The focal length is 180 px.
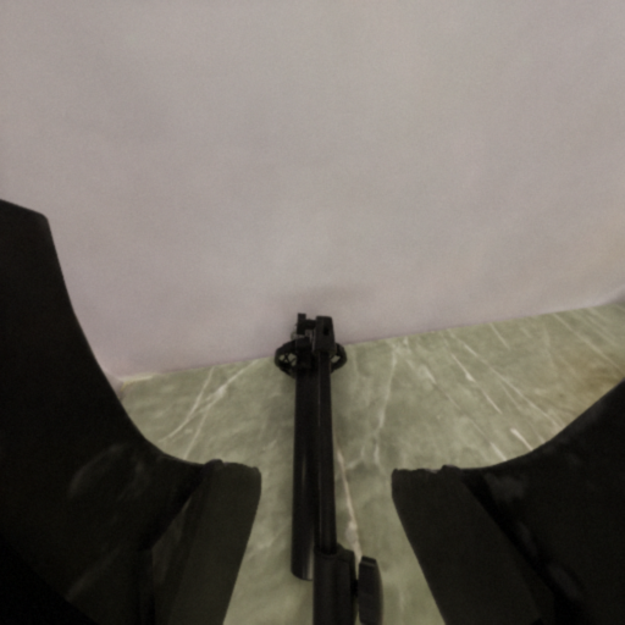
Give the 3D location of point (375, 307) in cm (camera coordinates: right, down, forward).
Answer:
(9.8, -0.9, 28.8)

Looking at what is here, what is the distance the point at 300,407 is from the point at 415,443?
0.148 metres

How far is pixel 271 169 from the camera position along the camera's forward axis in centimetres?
15.8

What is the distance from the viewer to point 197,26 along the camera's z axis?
108 mm

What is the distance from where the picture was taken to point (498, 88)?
0.141 metres

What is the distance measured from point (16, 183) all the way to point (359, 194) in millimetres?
274

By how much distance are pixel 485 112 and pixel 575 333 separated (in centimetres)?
44.4

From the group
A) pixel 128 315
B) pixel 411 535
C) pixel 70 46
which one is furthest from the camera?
pixel 128 315

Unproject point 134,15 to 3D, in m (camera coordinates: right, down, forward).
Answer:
(-0.099, -0.166, 0.103)

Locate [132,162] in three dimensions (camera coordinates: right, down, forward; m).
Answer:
(-0.140, -0.116, 0.143)

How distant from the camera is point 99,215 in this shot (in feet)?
0.532

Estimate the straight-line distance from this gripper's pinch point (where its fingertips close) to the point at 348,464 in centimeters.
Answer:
15.8

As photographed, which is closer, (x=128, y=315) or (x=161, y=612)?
(x=161, y=612)

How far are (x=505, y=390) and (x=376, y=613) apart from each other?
0.311 m

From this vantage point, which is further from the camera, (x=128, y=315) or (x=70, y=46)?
(x=128, y=315)

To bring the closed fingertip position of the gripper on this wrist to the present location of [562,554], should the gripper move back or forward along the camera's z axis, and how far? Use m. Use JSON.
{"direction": "back", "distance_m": 0.058}

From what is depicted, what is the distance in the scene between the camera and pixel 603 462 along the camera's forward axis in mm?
26

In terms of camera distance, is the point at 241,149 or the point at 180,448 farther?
the point at 180,448

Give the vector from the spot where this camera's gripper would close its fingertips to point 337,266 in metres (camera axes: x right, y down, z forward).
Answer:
(0.025, -0.131, 0.144)

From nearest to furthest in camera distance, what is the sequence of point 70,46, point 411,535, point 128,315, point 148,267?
point 411,535 → point 70,46 → point 148,267 → point 128,315

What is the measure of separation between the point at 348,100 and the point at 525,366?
1.395ft

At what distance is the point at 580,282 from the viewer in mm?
341

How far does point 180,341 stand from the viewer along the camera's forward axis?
10.43 inches

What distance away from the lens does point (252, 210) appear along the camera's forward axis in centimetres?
17.8

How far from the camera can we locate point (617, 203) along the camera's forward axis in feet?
0.764

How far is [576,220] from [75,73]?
1.656 ft

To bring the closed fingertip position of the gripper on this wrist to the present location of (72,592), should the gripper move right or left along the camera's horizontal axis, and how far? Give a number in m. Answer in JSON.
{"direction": "left", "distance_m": 0.035}
